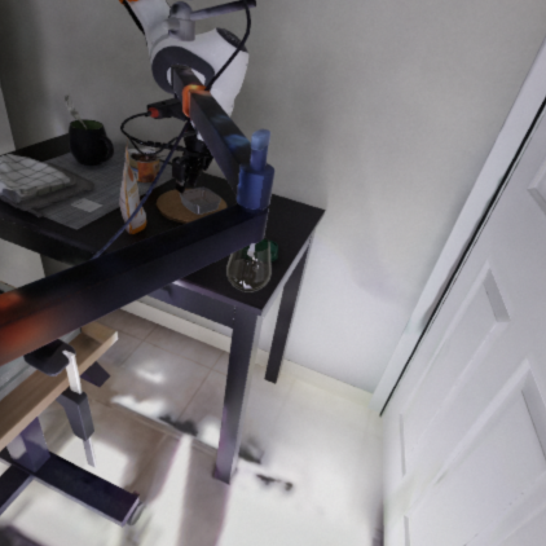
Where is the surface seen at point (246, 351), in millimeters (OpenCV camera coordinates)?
(-59, 173, 890)

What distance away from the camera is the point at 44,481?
1062 millimetres

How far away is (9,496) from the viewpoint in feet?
3.355

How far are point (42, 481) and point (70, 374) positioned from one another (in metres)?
0.676

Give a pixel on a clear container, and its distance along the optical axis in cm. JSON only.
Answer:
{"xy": [192, 197], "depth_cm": 107.9}

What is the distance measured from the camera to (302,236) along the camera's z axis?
1.044 m

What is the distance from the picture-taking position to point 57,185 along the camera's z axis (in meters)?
1.004

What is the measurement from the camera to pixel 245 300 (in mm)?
806

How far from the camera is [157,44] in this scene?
0.732 meters

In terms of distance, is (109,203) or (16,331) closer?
(16,331)

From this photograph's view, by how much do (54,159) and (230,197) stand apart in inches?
20.68

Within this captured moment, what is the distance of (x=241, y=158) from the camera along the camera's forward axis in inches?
10.10

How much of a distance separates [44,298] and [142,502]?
1.169m

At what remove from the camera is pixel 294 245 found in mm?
1002

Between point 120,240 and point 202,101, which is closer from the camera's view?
point 202,101

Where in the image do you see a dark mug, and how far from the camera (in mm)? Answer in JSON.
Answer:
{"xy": [89, 141], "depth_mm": 1119}

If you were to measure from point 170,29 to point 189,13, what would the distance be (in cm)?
2.7

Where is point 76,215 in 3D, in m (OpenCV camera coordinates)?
(-0.465, -0.136, 0.958)
